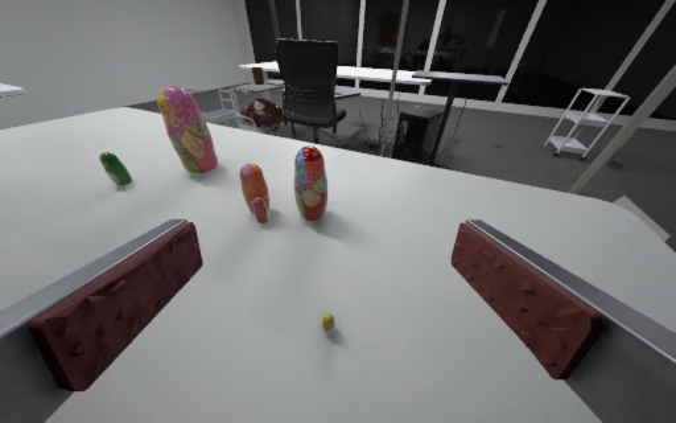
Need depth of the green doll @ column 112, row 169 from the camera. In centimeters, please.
43.0

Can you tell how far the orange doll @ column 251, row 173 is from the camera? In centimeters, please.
34.0

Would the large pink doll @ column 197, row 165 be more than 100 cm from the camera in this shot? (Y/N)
N.

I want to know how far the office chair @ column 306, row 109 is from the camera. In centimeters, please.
165.8

